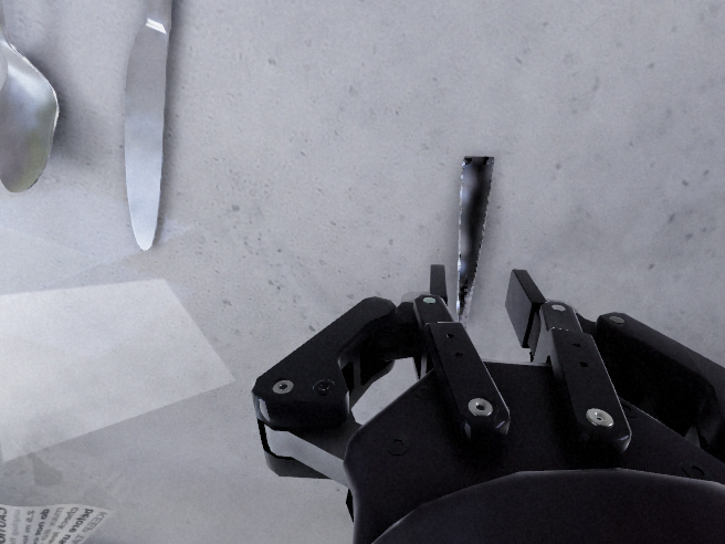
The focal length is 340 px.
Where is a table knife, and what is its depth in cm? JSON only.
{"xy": [153, 91], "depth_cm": 16.6}
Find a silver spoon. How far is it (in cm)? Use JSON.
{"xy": [30, 105], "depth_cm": 17.5}
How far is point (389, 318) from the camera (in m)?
0.117
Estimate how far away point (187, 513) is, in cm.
32.7
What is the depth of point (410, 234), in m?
0.194
